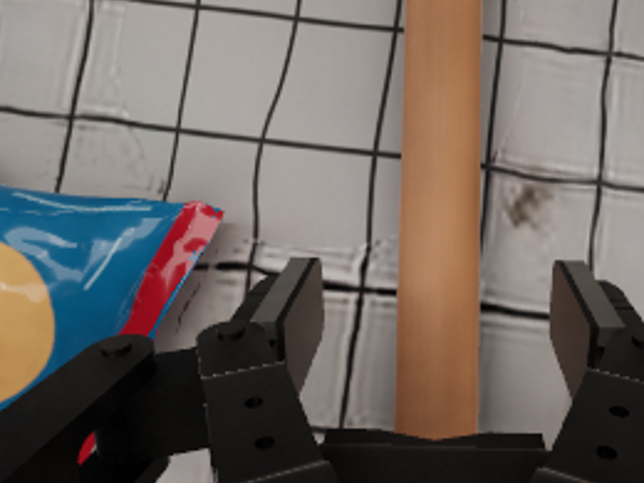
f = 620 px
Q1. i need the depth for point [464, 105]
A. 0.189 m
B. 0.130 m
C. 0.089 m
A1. A

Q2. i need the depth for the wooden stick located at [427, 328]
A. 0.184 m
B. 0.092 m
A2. A

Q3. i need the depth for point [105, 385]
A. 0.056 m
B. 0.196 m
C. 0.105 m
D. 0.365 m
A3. C

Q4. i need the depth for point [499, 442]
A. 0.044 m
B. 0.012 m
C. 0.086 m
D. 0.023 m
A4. C

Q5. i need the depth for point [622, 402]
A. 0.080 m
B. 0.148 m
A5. A

